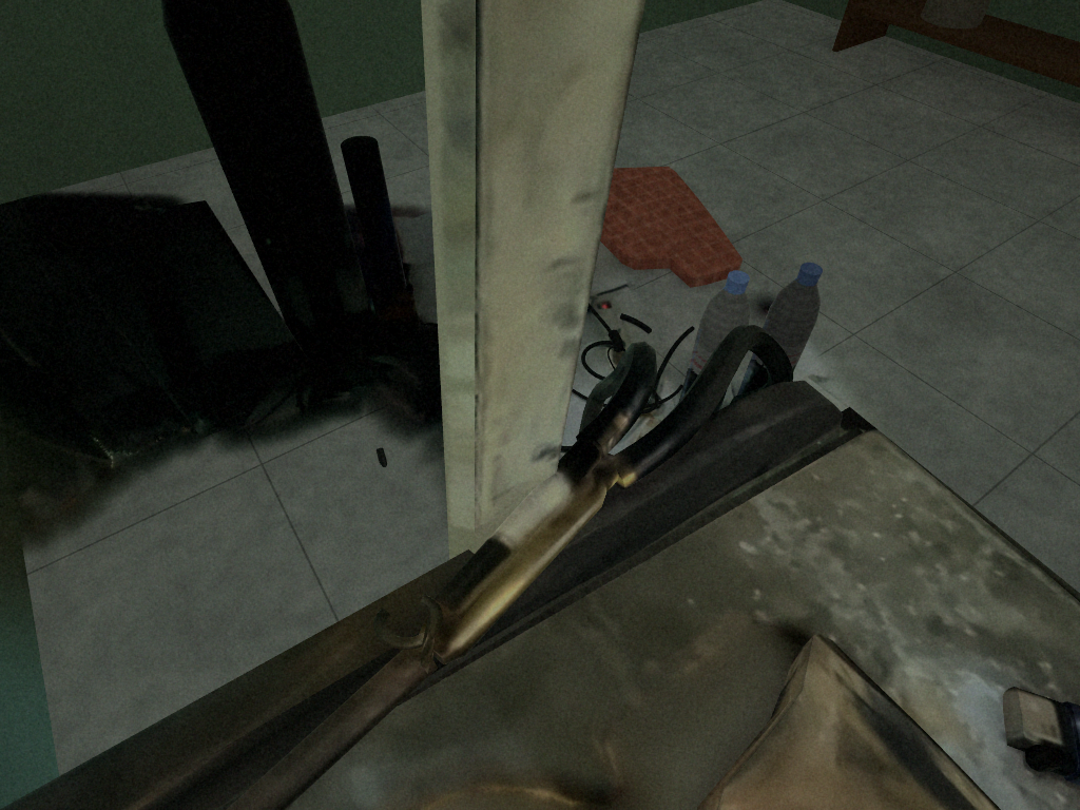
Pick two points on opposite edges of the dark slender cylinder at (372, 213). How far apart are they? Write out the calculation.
Physical size ≈ 42.8 cm
Edge pixels: (354, 136), (403, 338)
Size in the image = √((403 - 354)² + (338 - 136)²) = 208 px
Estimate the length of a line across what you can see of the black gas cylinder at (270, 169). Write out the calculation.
Physical size ≈ 17.8 cm
Edge pixels: (230, 186), (328, 146)
Size in the image = √((328 - 230)² + (186 - 146)²) = 106 px
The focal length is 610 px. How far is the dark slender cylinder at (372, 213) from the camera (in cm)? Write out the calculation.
Distance = focal length × physical size / size in the image = 610 × 42.8 / 208 = 125.5 cm
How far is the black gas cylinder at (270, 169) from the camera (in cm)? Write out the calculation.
Distance = focal length × physical size / size in the image = 610 × 17.8 / 106 = 102.4 cm
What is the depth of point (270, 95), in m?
0.919
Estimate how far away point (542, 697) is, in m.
0.216
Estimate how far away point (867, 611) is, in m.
0.237
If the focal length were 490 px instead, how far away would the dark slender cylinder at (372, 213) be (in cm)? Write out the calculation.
Distance = focal length × physical size / size in the image = 490 × 42.8 / 208 = 100.8 cm
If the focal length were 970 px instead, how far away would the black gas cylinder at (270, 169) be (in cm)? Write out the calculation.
Distance = focal length × physical size / size in the image = 970 × 17.8 / 106 = 162.9 cm
